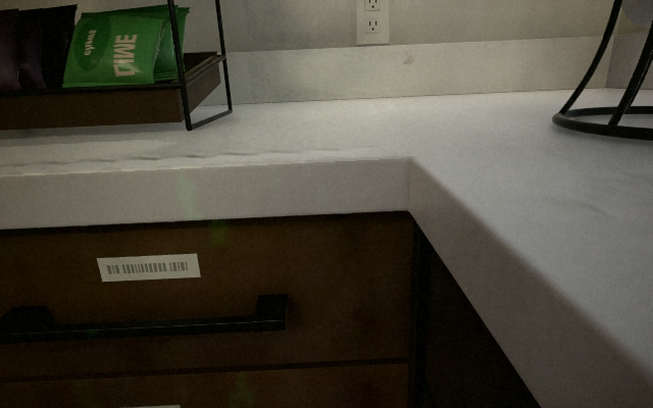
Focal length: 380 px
Tell me the distance between the camera and pixel (x=310, y=285). [m]
0.302
At what distance from the camera does pixel (x=542, y=160) appear in m?
0.219
Please verify whether the lens is less than 0.36 meters from pixel (x=367, y=188). Return a boolean.
True
